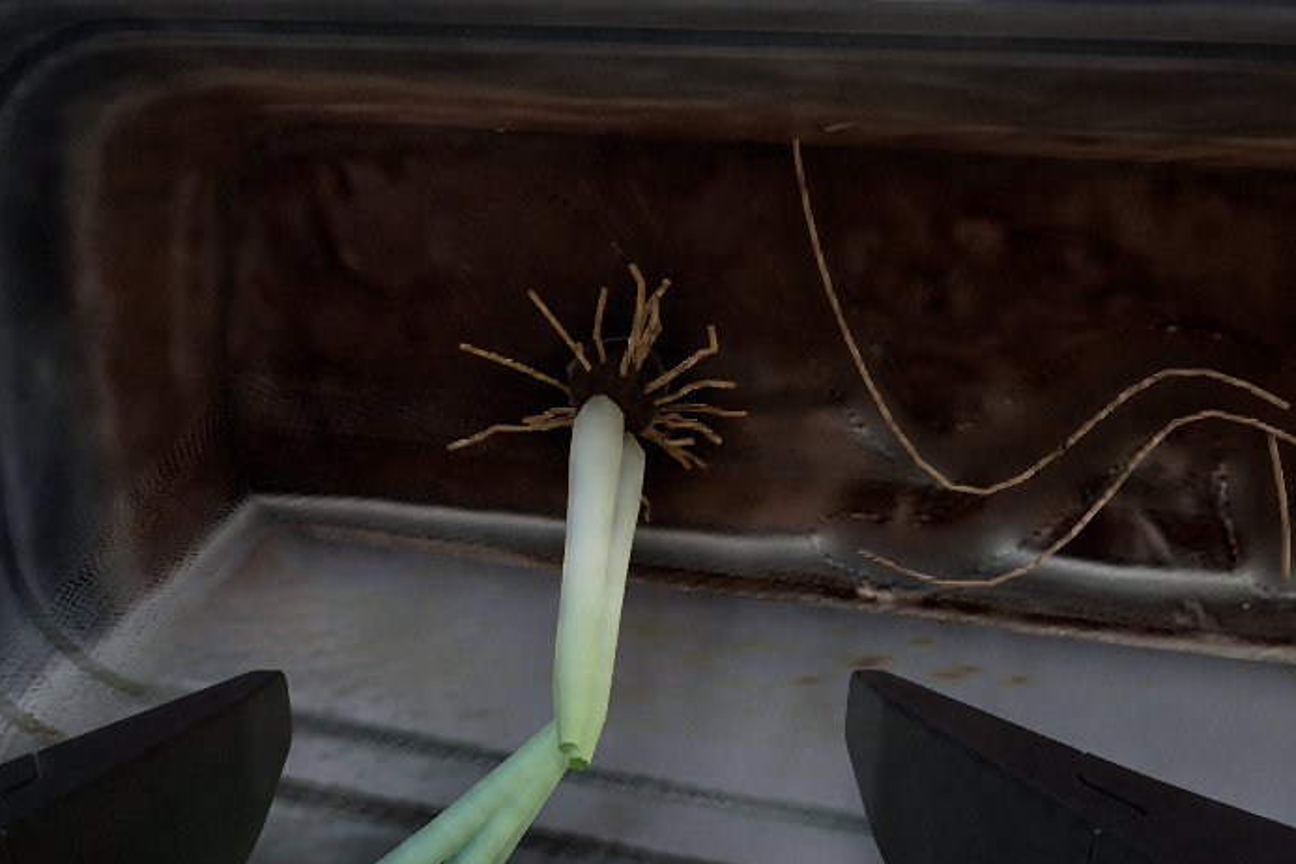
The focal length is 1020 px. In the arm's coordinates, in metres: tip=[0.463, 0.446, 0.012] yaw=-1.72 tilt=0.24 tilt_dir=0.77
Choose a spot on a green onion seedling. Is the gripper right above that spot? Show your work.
Green onion seedling: pixel (603, 414)
Going straight down, the gripper lands at: (581, 668)
Gap right in the image ≈ -0.005 m, after correcting for the viewing angle (in raw pixels, the point is right of the landing spot)
Gap up in the image ≈ 0.028 m
Image right, in the arm's axes = (cos(yaw), sin(yaw)) = (cos(-1.72), sin(-1.72)) = (-0.149, -0.989)
Image up, in the arm's axes = (-sin(yaw), cos(yaw)) = (0.989, -0.149)
Move = gap right × image right + gap up × image up = -0.005 × (-0.149, -0.989) + 0.028 × (0.989, -0.149) = (0.028, 0.001) m
Target = tip + move = (0.463, 0.446) + (0.028, 0.001) = (0.491, 0.447) m
Distance to move = √(0.028² + 0.001²) = 0.028 m
Lined up (within 0.02 m)? 0.028 ≥ 0.02, so no
